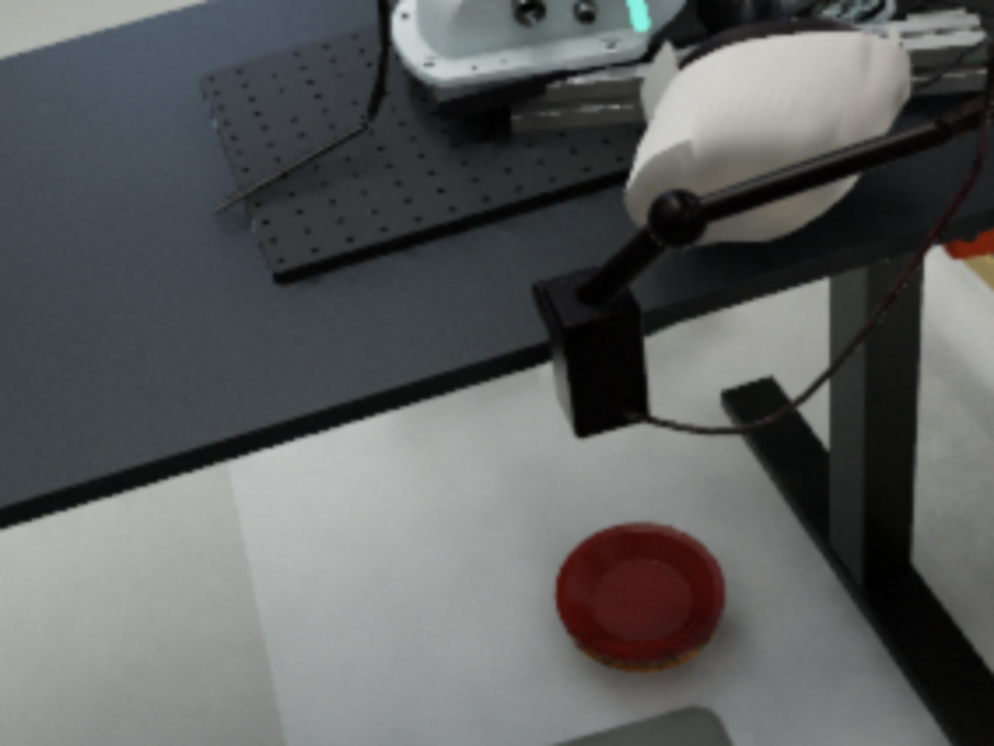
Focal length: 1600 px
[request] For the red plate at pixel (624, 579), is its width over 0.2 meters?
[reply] no
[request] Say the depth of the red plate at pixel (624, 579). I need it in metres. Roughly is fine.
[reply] about 1.7 meters
